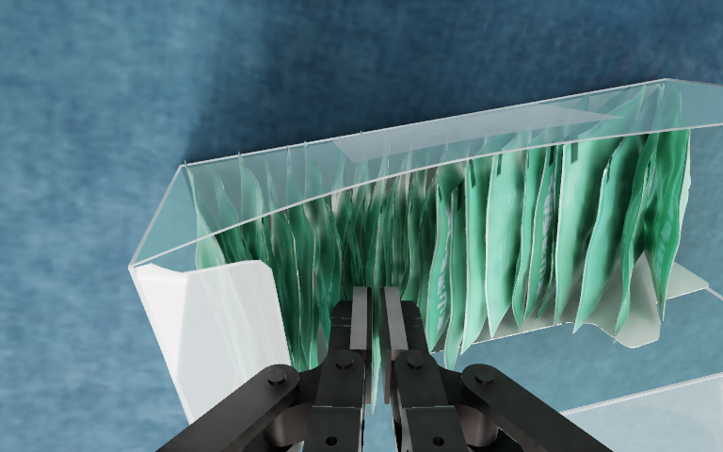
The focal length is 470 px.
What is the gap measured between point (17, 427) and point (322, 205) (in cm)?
22.6

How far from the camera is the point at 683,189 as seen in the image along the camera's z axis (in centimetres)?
18.2

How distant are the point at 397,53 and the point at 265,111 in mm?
65

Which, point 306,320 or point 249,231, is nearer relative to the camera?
point 306,320

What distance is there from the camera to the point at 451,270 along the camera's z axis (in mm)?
182

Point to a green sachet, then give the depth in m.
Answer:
(666,182), 0.205 m

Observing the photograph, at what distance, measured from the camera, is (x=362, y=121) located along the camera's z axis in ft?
0.72

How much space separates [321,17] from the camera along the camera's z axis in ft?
0.65

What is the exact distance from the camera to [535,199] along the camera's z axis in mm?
204

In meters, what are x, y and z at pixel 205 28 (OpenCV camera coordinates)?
(-0.064, -0.081, 0.193)

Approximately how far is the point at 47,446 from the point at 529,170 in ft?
0.98

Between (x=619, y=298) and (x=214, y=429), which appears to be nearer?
(x=214, y=429)

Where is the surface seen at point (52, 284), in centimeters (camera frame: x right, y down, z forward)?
(-15.1, 2.9, 22.8)

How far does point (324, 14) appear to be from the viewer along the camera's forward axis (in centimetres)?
19.7

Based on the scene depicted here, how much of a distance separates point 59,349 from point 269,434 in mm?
174

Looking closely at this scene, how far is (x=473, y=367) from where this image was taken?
0.429ft

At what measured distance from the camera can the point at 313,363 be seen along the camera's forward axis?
6.85 inches

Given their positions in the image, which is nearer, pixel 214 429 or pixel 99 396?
pixel 214 429
